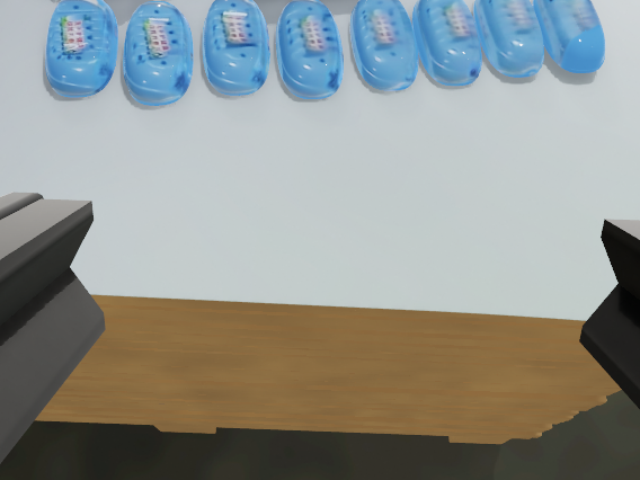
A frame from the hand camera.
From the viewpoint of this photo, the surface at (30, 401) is 7.2 centimetres away.
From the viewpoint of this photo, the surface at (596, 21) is 55.4 centimetres away.
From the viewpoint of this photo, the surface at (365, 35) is 53.7 centimetres away.
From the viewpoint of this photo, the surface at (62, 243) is 8.1 centimetres away.
